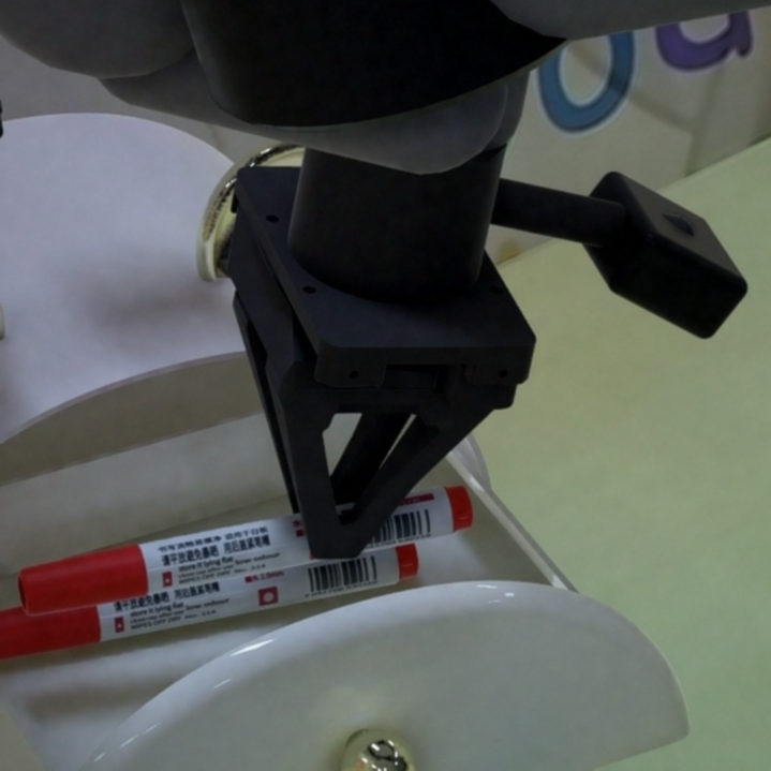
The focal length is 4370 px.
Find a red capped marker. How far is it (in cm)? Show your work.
Location: (284, 542)
Endpoints: (226, 527), (235, 577)
Size in the image = √((235 - 226)² + (577 - 527)²) = 51 px
True size ≈ 1.5 cm
Depth = focal length · true size / size in the image = 4370 · 1.5 / 51 = 128.5 cm
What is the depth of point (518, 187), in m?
1.27
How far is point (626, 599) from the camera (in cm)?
162.8
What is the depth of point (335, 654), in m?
1.24
